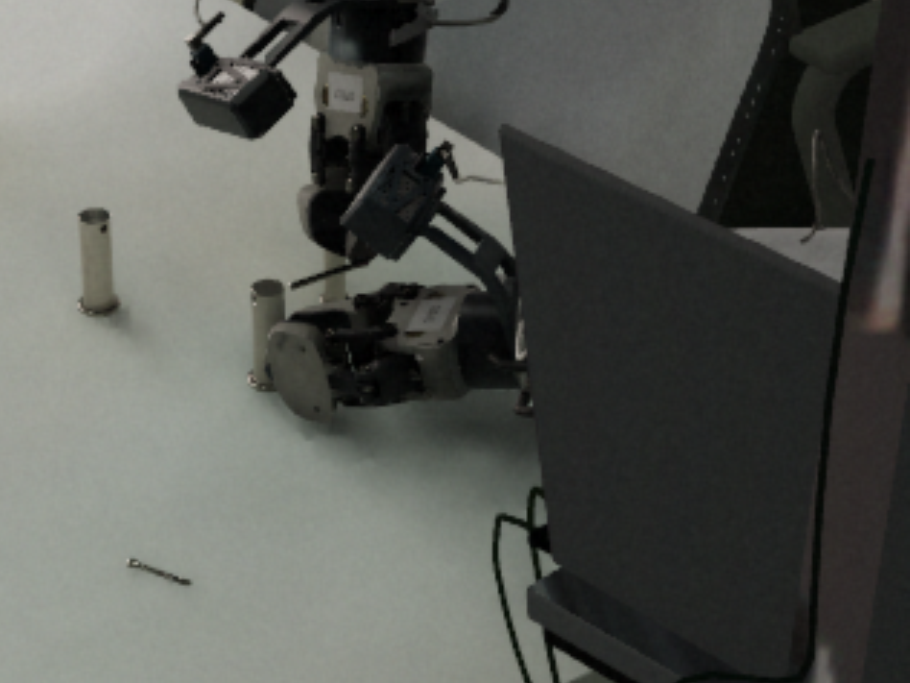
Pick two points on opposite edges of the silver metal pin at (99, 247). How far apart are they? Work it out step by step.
Actual span ≈ 6.9 cm
Opposite edges: (99, 208), (99, 317)
Span in pixels = 317 - 208 = 109 px
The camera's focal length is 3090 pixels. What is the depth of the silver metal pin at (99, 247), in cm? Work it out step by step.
Distance from the camera = focal length * actual span / span in pixels = 3090 * 6.9 / 109 = 195.6 cm
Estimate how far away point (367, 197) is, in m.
1.668
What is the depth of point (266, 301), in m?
1.775
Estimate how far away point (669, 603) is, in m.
1.312
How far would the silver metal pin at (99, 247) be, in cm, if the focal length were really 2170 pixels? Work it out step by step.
Distance from the camera = focal length * actual span / span in pixels = 2170 * 6.9 / 109 = 137.4 cm
